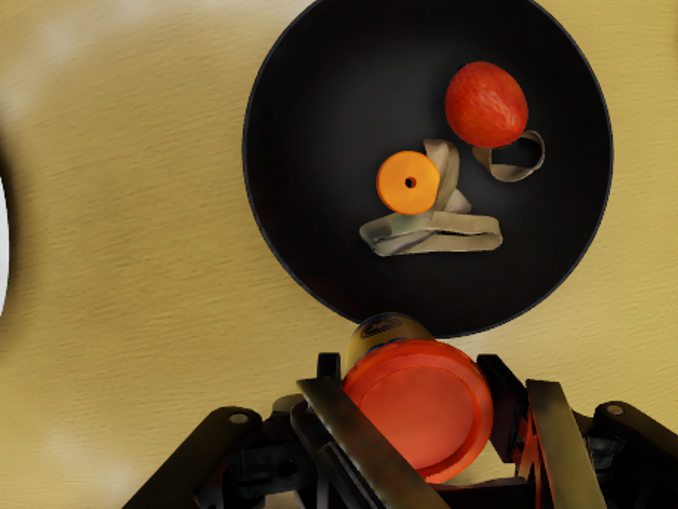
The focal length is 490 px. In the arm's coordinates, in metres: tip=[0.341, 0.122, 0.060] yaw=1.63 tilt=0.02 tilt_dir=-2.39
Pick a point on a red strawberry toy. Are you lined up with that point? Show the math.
Red strawberry toy: at (502, 108)
Spot straight below the gripper: (395, 350)
Offset right in the picture ≈ 0.052 m
Offset up in the picture ≈ 0.105 m
Picture right, in the arm's axes = (cos(yaw), sin(yaw)) = (cos(1.63), sin(1.63)) = (-0.059, 0.998)
Picture up, in the arm's axes = (-sin(yaw), cos(yaw)) = (-0.998, -0.059)
Move = offset right * picture right + offset up * picture up = 0.052 * (-0.059, 0.998) + 0.105 * (-0.998, -0.059) = (-0.108, 0.046) m
Goal = tip + move = (0.341, 0.122) + (-0.108, 0.046) = (0.233, 0.168) m
Distance to move = sqrt((-0.108)^2 + 0.046^2) = 0.117 m
Lined up (within 0.02 m)? 0.117 >= 0.02, so no
